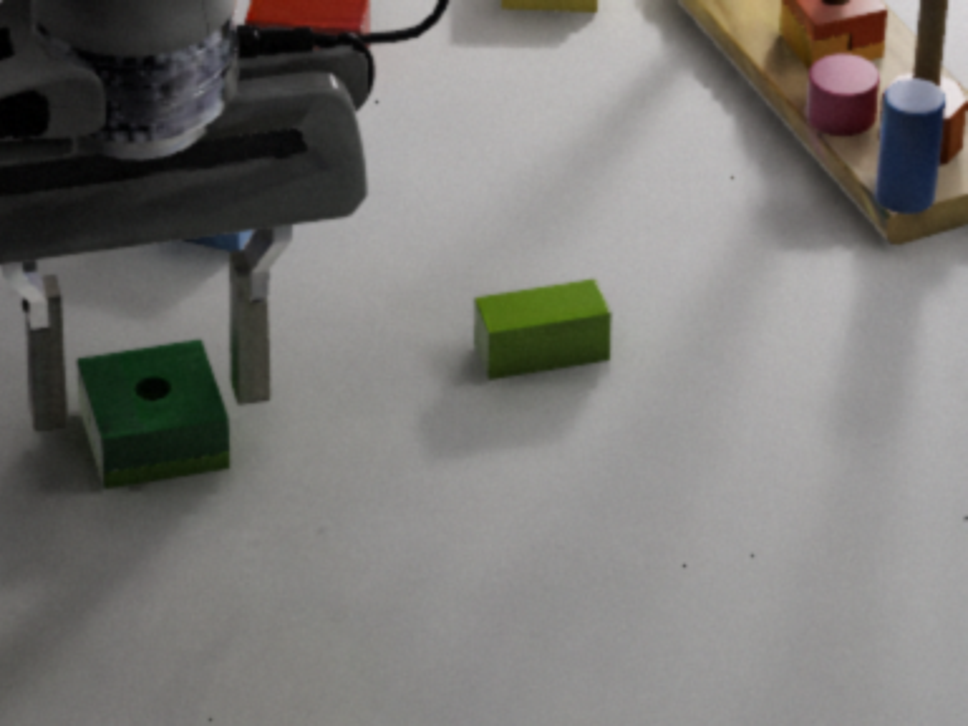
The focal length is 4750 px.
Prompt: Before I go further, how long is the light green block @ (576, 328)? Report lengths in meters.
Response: 0.07m

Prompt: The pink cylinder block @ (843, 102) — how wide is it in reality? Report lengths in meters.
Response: 0.03m

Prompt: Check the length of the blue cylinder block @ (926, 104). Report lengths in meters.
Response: 0.07m

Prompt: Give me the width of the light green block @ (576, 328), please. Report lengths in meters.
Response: 0.04m

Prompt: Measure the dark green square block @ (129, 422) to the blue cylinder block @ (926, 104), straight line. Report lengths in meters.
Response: 0.42m

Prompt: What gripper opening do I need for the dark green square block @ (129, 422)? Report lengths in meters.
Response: 0.06m

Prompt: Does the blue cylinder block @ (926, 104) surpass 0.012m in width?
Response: yes

